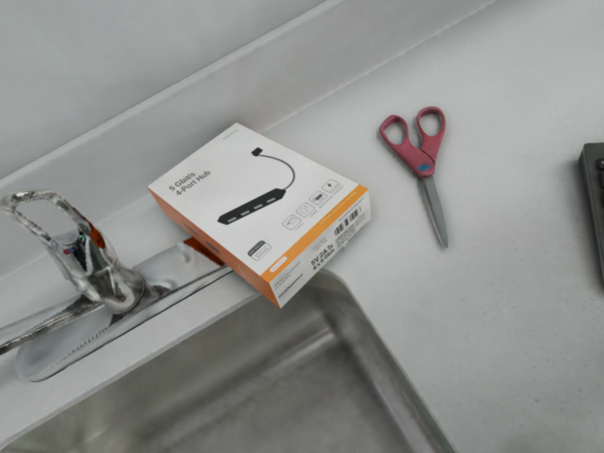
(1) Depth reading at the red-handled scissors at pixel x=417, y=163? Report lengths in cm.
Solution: 40.7 centimeters
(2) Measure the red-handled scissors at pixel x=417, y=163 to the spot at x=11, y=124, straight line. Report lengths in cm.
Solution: 39.9 centimeters
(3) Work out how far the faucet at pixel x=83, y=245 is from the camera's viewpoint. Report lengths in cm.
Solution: 32.7 centimeters
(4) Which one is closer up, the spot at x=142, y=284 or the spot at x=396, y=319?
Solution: the spot at x=396, y=319
